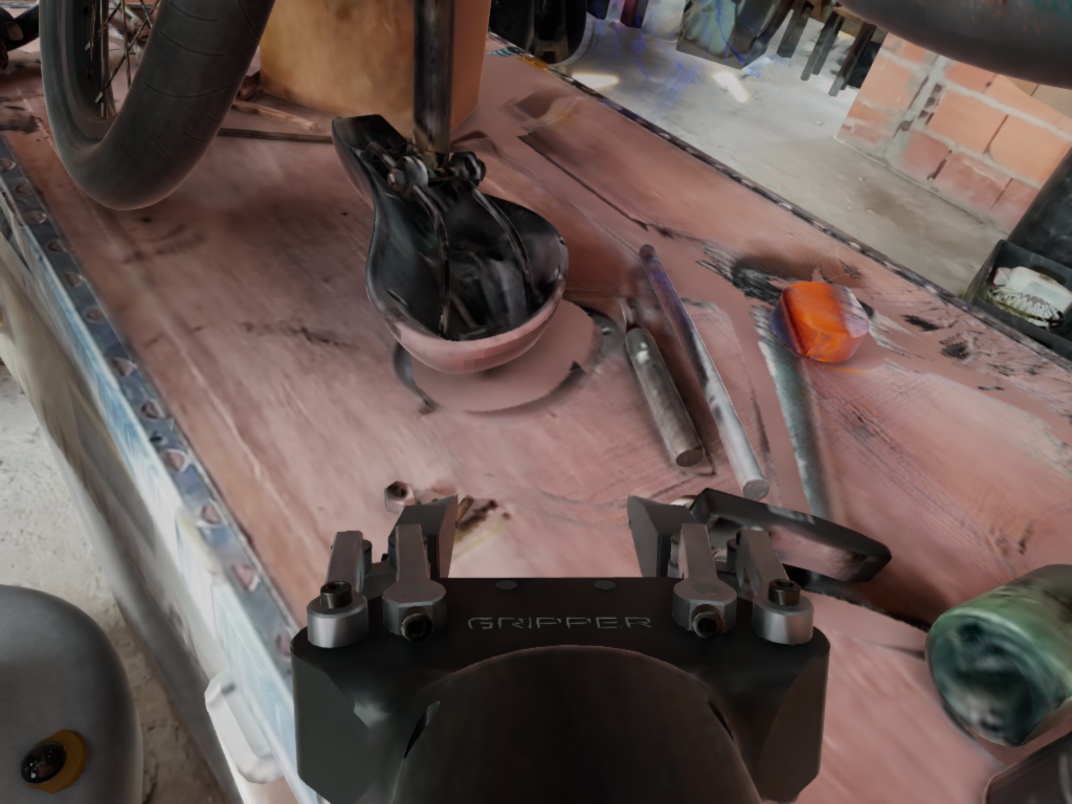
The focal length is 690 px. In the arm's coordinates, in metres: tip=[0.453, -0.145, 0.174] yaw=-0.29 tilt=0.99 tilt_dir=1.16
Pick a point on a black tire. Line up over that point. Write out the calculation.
Black tire: at (158, 156)
Where the gripper would land: (493, 651)
Gap right in the picture ≈ -0.210 m
Gap up in the picture ≈ 0.232 m
Picture right, in the arm's axes = (cos(yaw), sin(yaw)) = (cos(-0.29), sin(-0.29)) = (0.958, -0.286)
Picture up, in the arm's axes = (-sin(yaw), cos(yaw)) = (0.286, 0.958)
Move = gap right · picture right + gap up · picture up = -0.210 · (0.958, -0.286) + 0.232 · (0.286, 0.958) = (-0.135, 0.282) m
New position = tip + move = (0.453, -0.145) + (-0.135, 0.282) = (0.318, 0.137) m
Length of the move = √((-0.135)² + 0.282²) = 0.313 m
Already lined up (within 0.02 m)? 0.313 ≥ 0.02, so no
